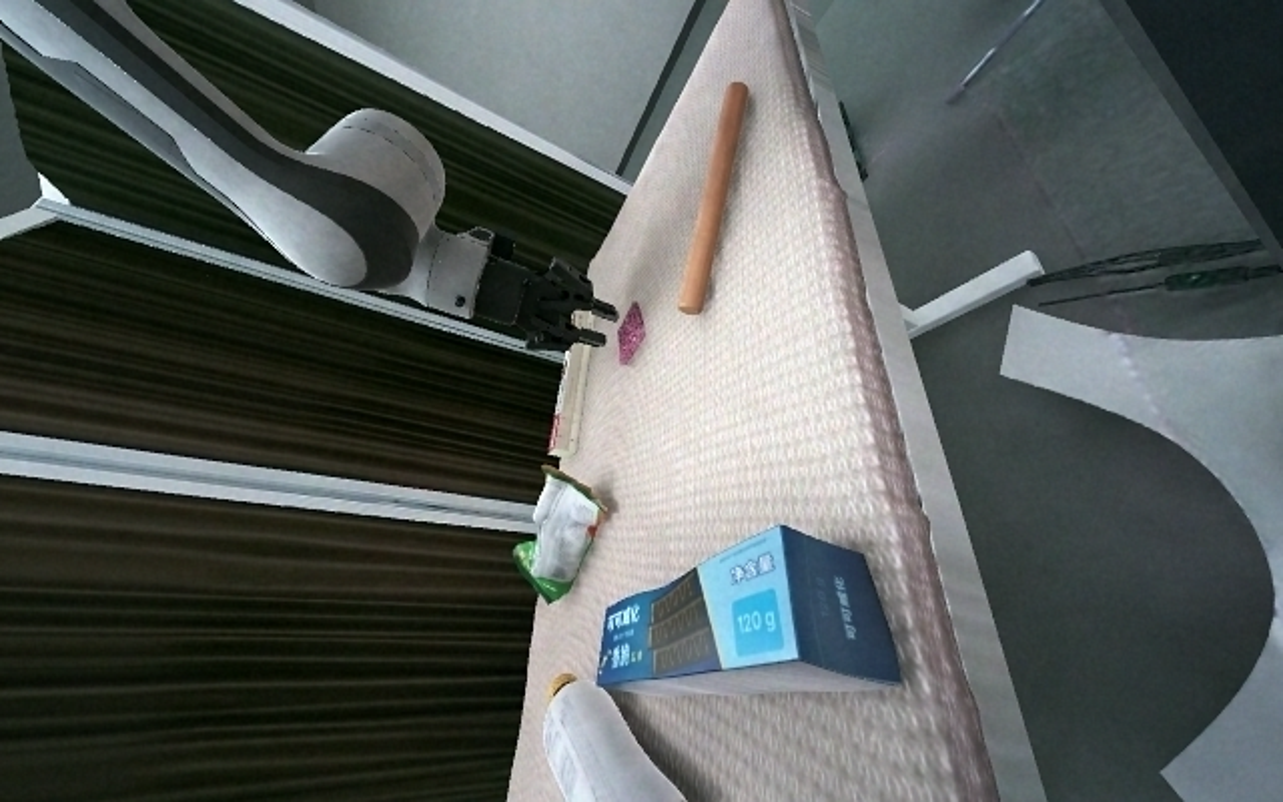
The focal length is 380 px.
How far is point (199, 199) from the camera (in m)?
0.76
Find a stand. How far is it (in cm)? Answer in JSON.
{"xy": [975, 71], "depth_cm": 89.5}
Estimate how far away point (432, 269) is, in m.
0.41
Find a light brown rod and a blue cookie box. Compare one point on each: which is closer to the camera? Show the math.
Light brown rod: at (738, 99), depth ~ 37.8 cm
Blue cookie box: at (662, 642), depth ~ 21.5 cm
Depths: 21.5 < 37.8
Closer: blue cookie box
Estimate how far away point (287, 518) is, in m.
0.61
